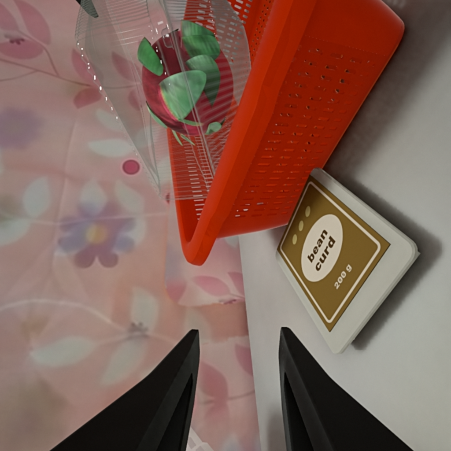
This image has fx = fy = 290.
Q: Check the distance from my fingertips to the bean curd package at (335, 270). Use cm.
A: Looks like 12.3 cm.
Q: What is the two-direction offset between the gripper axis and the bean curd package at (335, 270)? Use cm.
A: The gripper should go 6.7 cm right and 2.8 cm down.
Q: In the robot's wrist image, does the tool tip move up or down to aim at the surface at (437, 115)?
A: The gripper should go up.
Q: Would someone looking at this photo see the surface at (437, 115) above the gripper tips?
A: Yes.
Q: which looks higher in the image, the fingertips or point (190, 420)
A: In the image, the fingertips appear higher than point (190, 420).
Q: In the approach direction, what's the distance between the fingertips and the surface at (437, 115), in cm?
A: 10.3 cm along the approach axis.
